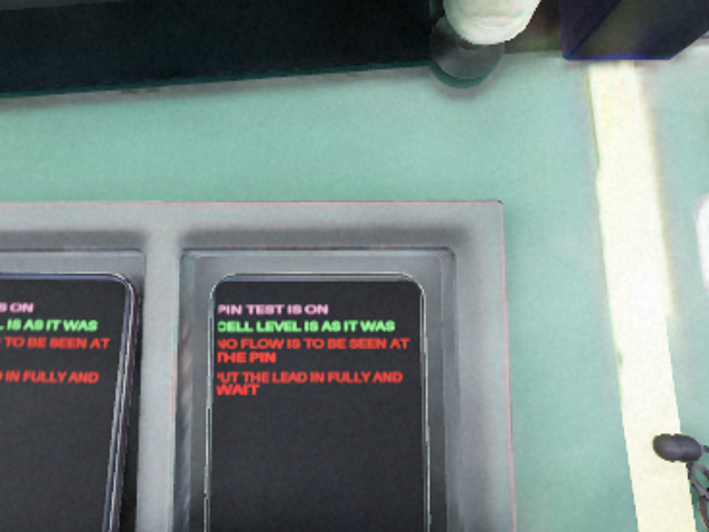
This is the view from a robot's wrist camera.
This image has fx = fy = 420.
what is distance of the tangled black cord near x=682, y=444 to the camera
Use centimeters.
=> 14.7 cm
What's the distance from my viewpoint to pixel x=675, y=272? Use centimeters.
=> 16.1 cm
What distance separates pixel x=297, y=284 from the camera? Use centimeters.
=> 14.1 cm
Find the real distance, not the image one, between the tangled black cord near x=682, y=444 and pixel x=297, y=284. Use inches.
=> 5.6 in
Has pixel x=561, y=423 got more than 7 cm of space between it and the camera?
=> Yes
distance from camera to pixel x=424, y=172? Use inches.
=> 6.3 in
